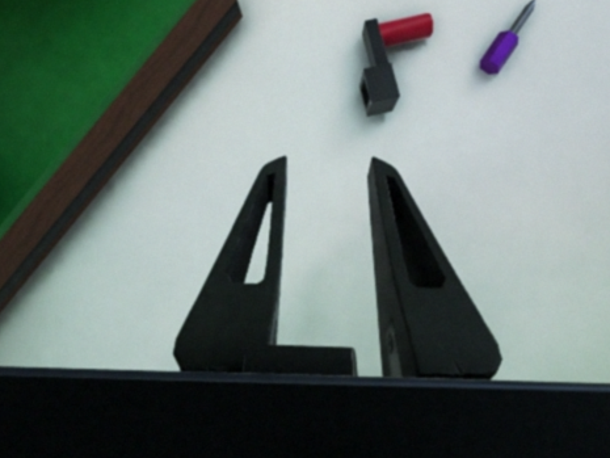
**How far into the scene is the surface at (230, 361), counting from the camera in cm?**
6.6 centimetres

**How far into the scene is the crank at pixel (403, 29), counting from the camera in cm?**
20.0 centimetres

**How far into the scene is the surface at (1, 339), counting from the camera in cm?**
21.8 centimetres

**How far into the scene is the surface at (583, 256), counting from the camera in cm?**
21.4 centimetres

